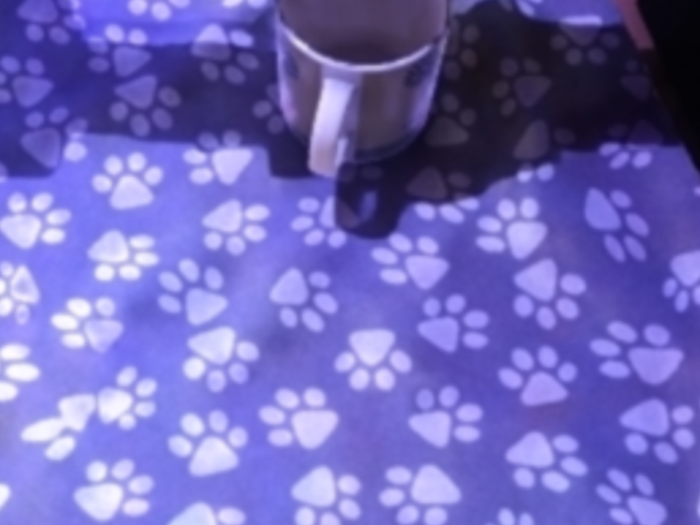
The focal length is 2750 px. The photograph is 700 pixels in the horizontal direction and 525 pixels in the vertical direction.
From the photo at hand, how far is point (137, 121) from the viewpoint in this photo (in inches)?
55.91

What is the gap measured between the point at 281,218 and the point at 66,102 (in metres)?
0.133

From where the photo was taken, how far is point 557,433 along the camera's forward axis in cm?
133.1

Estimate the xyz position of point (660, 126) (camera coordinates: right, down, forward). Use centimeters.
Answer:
(15.8, -7.0, 141.5)

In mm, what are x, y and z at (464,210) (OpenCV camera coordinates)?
(58, -26, 1403)

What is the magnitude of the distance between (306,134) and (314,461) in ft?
0.602

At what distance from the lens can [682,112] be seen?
1.451m

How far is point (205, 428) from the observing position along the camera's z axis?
1323 millimetres

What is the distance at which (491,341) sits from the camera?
1.360m

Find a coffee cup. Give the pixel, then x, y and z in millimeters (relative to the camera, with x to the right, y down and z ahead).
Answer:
[379,31], at (16, -121, 1439)

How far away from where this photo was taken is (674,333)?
1.362 m

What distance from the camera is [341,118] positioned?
134.0 cm

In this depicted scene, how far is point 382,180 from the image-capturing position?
141.1cm
